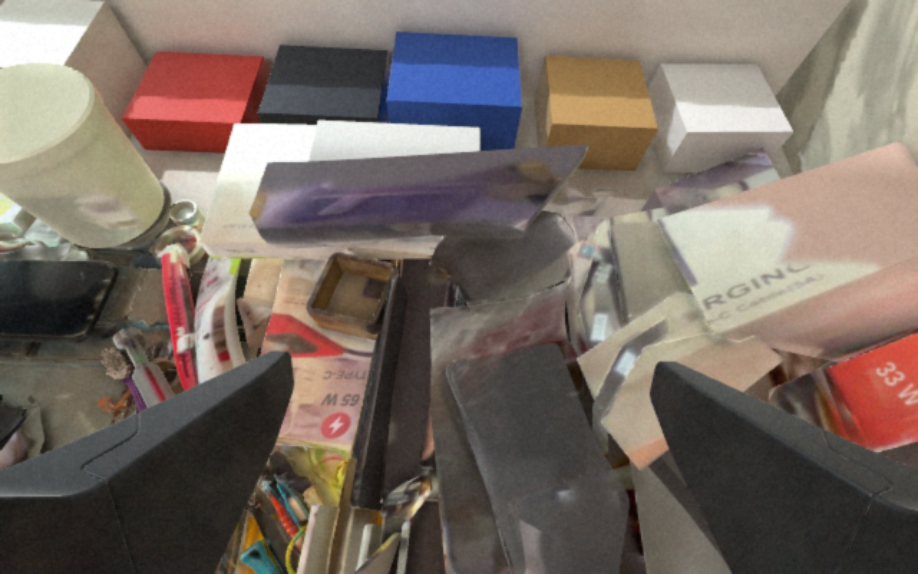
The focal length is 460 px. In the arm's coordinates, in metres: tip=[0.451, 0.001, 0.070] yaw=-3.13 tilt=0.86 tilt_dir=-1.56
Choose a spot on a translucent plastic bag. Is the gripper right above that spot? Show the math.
Translucent plastic bag: at (504, 320)
Spot straight below the gripper: (452, 464)
Gap right in the picture ~ 0.032 m
Gap up in the picture ~ 0.092 m
Picture right, in the arm's axes = (cos(yaw), sin(yaw)) = (cos(-3.13), sin(-3.13)) = (-1.000, -0.012)
Picture up, in the arm's axes = (-sin(yaw), cos(yaw)) = (0.012, -1.000)
Move = gap right * picture right + gap up * picture up = 0.032 * (-1.000, -0.012) + 0.092 * (0.012, -1.000) = (-0.031, -0.092) m
New position = tip + move = (0.451, 0.001) + (-0.031, -0.092) = (0.420, -0.091) m
Distance to move = sqrt((-0.031)**2 + (-0.092)**2) = 0.097 m
Lined up (within 0.02 m)? 0.097 >= 0.02, so no
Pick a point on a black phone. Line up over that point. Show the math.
Black phone: at (59, 284)
Spot straight below the gripper: (452, 464)
Gap right in the picture ~ -0.327 m
Gap up in the picture ~ 0.142 m
Picture right, in the arm's axes = (cos(yaw), sin(yaw)) = (cos(-3.13), sin(-3.13)) = (-1.000, -0.012)
Picture up, in the arm's axes = (-sin(yaw), cos(yaw)) = (0.012, -1.000)
Move = gap right * picture right + gap up * picture up = -0.327 * (-1.000, -0.012) + 0.142 * (0.012, -1.000) = (0.329, -0.138) m
New position = tip + move = (0.451, 0.001) + (0.329, -0.138) = (0.780, -0.137) m
Distance to move = sqrt(0.329**2 + (-0.138)**2) = 0.357 m
Lined up to begin with (within 0.02 m)? 0.357 >= 0.02, so no
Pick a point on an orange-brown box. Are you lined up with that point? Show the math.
Orange-brown box: at (618, 114)
Spot straight below the gripper: (452, 464)
Gap right in the picture ~ 0.157 m
Gap up in the picture ~ 0.329 m
Picture right, in the arm's axes = (cos(yaw), sin(yaw)) = (cos(-3.13), sin(-3.13)) = (-1.000, -0.012)
Picture up, in the arm's axes = (-sin(yaw), cos(yaw)) = (0.012, -1.000)
Move = gap right * picture right + gap up * picture up = 0.157 * (-1.000, -0.012) + 0.329 * (0.012, -1.000) = (-0.153, -0.331) m
New position = tip + move = (0.451, 0.001) + (-0.153, -0.331) = (0.298, -0.330) m
Distance to move = sqrt((-0.153)**2 + (-0.331)**2) = 0.365 m
Lined up (within 0.02 m)? 0.365 >= 0.02, so no
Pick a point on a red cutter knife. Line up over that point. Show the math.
Red cutter knife: at (184, 335)
Spot straight below the gripper: (452, 464)
Gap right in the picture ~ -0.209 m
Gap up in the picture ~ 0.097 m
Picture right, in the arm's axes = (cos(yaw), sin(yaw)) = (cos(-3.13), sin(-3.13)) = (-1.000, -0.012)
Picture up, in the arm's axes = (-sin(yaw), cos(yaw)) = (0.012, -1.000)
Move = gap right * picture right + gap up * picture up = -0.209 * (-1.000, -0.012) + 0.097 * (0.012, -1.000) = (0.210, -0.094) m
New position = tip + move = (0.451, 0.001) + (0.210, -0.094) = (0.661, -0.093) m
Distance to move = sqrt(0.210**2 + (-0.094)**2) = 0.230 m
Lined up to begin with (within 0.02 m)? 0.230 >= 0.02, so no
